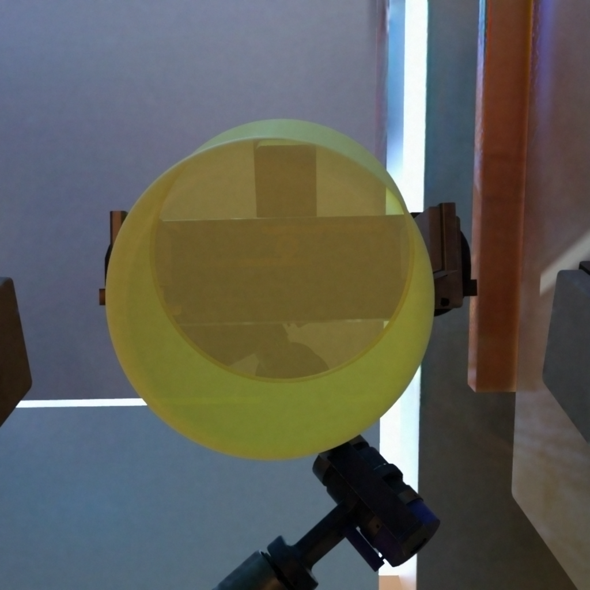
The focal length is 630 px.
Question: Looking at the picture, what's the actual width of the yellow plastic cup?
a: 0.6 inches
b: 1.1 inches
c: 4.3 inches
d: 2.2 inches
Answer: d

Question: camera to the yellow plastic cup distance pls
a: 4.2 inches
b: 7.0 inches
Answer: a

